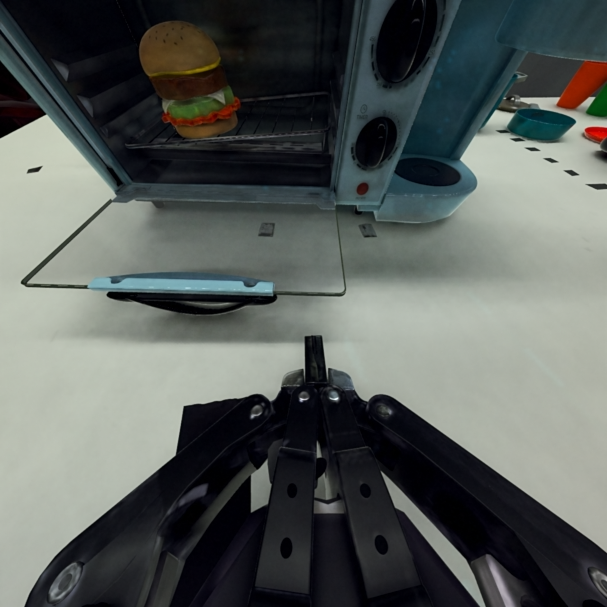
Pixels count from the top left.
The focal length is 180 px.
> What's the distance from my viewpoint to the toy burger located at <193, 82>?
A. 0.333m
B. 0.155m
B
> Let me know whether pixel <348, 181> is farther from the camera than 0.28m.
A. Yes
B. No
B
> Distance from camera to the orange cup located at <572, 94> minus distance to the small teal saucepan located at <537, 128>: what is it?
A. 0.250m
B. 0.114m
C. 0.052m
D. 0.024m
B
